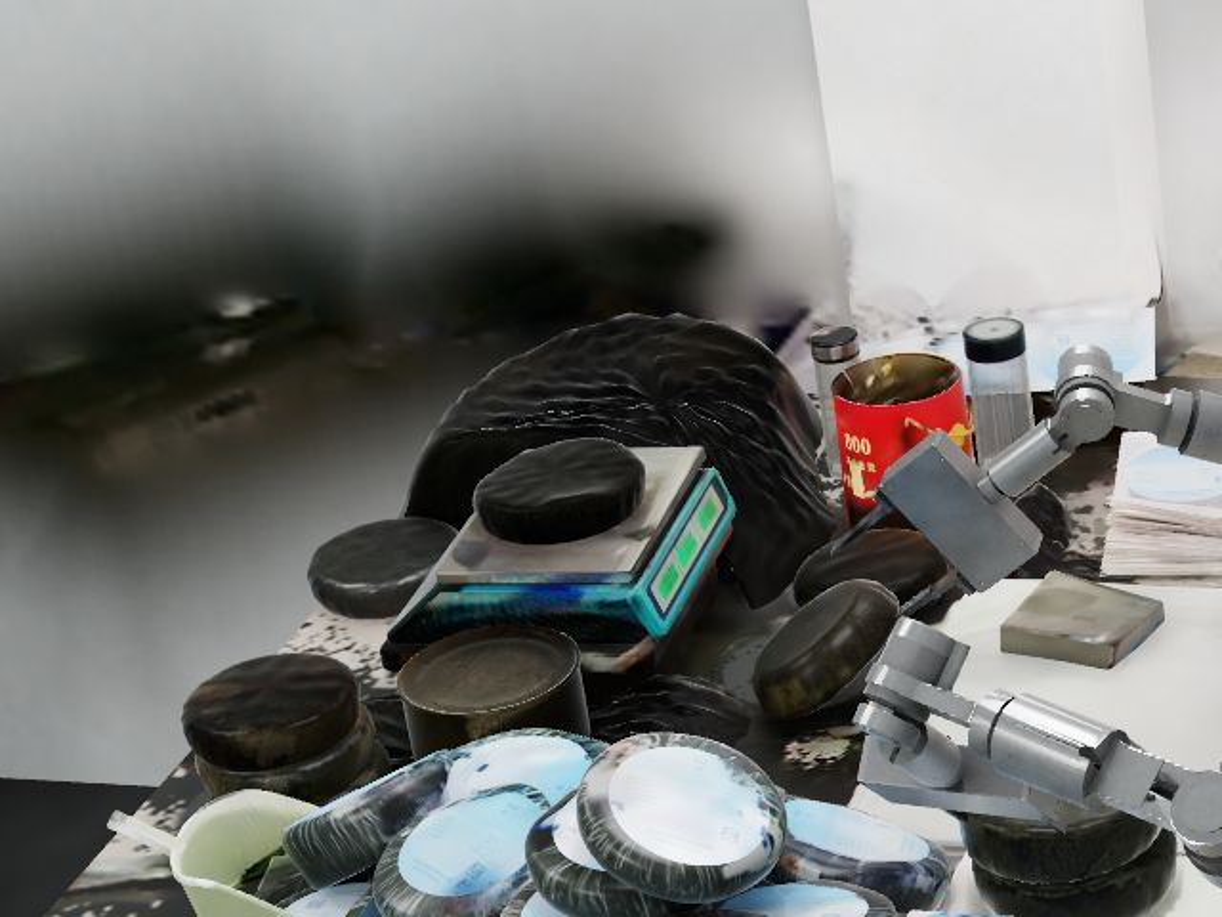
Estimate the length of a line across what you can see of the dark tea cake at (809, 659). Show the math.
Real size ≈ 18.9 cm
Opposite edges: (760, 704), (887, 590)
Size in the image = √((887 - 760)² + (704 - 590)²) = 171 px
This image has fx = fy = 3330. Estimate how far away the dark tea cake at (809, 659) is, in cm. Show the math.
Depth = focal length × real size / size in the image = 3330 × 18.9 / 171 = 368.1 cm
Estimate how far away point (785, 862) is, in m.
3.225
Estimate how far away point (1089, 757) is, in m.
2.748
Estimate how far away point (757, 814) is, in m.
3.013
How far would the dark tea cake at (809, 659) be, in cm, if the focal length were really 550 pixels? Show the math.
Depth = focal length × real size / size in the image = 550 × 18.9 / 171 = 60.8 cm
